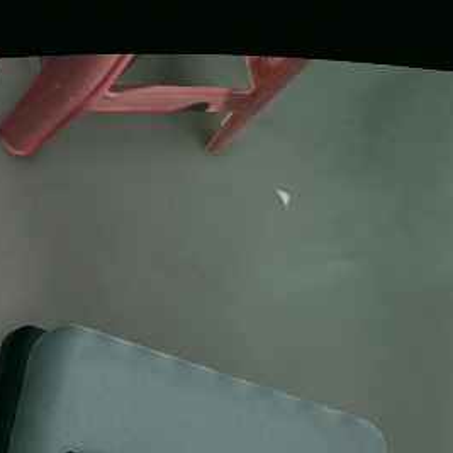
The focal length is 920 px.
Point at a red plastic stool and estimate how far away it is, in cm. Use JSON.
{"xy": [48, 102], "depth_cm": 108.3}
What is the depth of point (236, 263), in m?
1.316
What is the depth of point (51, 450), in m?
0.897
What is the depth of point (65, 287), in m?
1.167
